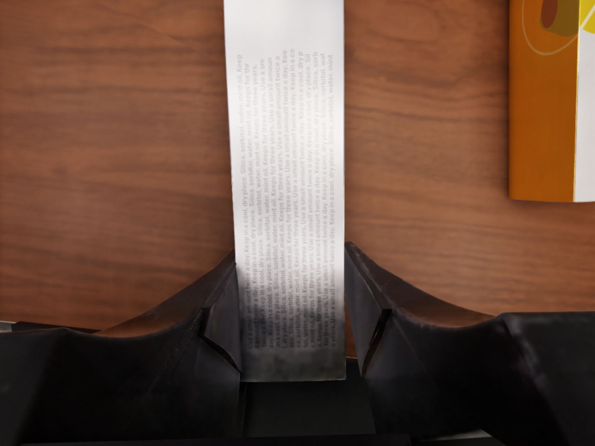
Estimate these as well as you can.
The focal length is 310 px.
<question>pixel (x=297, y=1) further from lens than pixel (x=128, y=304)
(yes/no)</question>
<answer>No</answer>
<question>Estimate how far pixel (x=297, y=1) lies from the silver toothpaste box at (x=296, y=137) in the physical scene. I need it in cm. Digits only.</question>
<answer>4.7</answer>
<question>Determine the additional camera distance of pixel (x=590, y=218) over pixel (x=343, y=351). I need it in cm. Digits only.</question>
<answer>3.7</answer>
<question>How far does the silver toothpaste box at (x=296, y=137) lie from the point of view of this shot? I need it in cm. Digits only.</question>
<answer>11.5</answer>
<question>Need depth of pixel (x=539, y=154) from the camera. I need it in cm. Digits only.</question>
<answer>13.7</answer>
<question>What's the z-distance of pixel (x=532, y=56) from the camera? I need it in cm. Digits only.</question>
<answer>13.7</answer>
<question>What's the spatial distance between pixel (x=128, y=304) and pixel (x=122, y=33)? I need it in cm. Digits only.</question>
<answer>13.5</answer>
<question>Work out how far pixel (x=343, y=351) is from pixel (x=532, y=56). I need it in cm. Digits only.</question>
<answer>15.0</answer>
